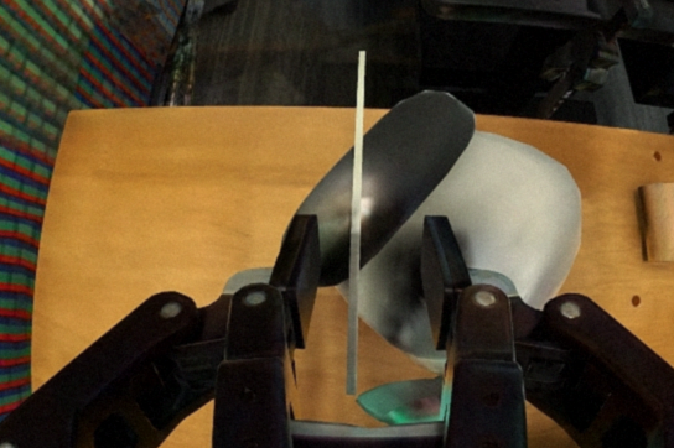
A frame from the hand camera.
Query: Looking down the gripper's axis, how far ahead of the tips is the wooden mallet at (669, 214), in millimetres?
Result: 119 millimetres in the pointing direction.
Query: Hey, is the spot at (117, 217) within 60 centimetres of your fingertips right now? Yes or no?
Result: Yes
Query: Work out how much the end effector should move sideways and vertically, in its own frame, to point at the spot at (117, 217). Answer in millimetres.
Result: It's 210 millimetres left and 74 millimetres down.
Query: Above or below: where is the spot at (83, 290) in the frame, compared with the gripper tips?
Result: In the frame, the spot at (83, 290) is below the gripper tips.
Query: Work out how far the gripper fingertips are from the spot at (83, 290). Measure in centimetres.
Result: 29.0 centimetres from the fingertips.
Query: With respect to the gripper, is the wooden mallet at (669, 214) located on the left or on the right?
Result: Should be right.
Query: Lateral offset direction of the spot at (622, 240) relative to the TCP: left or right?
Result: From what I can see, right.
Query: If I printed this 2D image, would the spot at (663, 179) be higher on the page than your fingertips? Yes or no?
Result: Yes.
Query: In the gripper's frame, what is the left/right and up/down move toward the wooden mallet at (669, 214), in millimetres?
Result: Move 235 millimetres right and 59 millimetres down.
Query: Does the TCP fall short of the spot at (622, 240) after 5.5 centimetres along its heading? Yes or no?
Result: Yes
